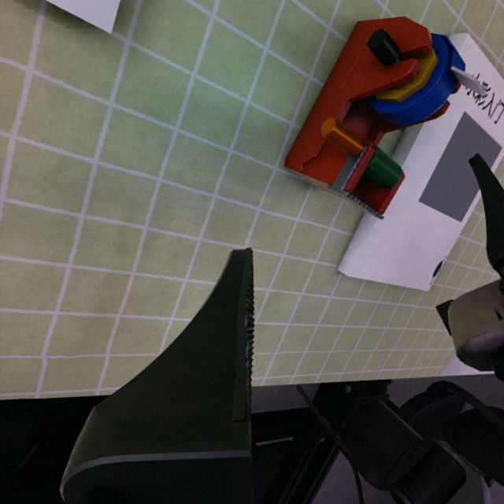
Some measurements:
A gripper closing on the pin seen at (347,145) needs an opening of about 1.3 cm.
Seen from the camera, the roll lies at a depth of 26.1 cm.
